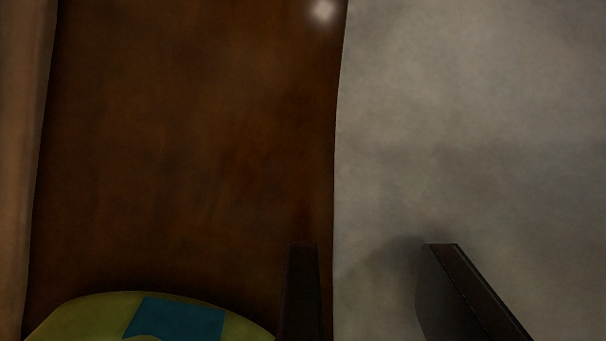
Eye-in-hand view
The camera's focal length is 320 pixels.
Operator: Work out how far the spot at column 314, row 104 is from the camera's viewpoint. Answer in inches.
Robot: Maybe 3.0 inches.
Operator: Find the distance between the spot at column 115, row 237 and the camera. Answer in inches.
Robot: It's about 3.5 inches away.
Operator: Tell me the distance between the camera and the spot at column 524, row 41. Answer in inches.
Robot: Approximately 2.7 inches.
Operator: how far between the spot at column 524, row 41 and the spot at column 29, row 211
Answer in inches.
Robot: It comes to 5.0 inches.
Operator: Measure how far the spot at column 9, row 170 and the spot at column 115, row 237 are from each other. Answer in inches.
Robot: I'd say 1.1 inches.
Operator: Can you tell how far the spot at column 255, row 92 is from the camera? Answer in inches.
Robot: 2.9 inches or so.
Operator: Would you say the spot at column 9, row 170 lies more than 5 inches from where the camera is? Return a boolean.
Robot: False
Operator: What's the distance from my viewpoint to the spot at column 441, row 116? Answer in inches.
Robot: Roughly 2.8 inches.
